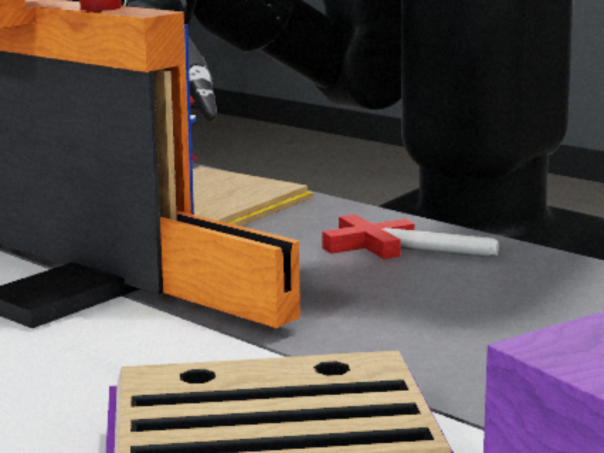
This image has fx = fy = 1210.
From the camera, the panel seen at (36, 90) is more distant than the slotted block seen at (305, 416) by 236 mm.
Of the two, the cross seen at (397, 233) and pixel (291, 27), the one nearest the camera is the cross seen at (397, 233).
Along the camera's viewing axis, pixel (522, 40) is 1074 mm out.
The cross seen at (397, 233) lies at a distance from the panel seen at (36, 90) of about 254 mm.
